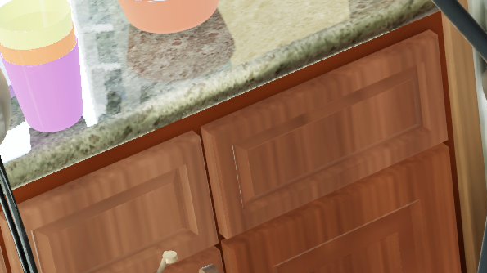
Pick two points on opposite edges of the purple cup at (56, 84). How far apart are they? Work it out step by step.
True size ≈ 6.5 cm
Edge pixels: (15, 94), (80, 80)
Apparent size = √((80 − 15)² + (94 − 80)²) = 66 px
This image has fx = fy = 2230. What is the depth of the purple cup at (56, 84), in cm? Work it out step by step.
Distance from the camera = focal length × true size / apparent size = 2230 × 6.5 / 66 = 219.6 cm
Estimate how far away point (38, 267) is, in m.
2.26
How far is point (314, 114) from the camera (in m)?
2.38
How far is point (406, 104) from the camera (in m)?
2.44
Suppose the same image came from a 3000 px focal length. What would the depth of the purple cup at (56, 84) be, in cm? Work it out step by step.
Distance from the camera = focal length × true size / apparent size = 3000 × 6.5 / 66 = 295.5 cm
